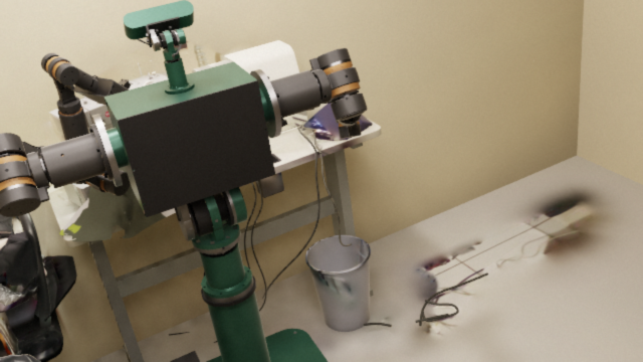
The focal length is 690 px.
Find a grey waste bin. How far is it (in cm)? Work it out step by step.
Position in the image: (339, 275)
Edge pixels: (314, 283), (369, 283)
Apparent span = 369 - 314 = 55 px
Real span ≈ 20.2 cm
Depth = focal length * real span / apparent span = 690 * 20.2 / 55 = 253.4 cm
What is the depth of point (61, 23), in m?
2.15
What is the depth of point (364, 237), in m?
3.06
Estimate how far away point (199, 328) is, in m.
2.73
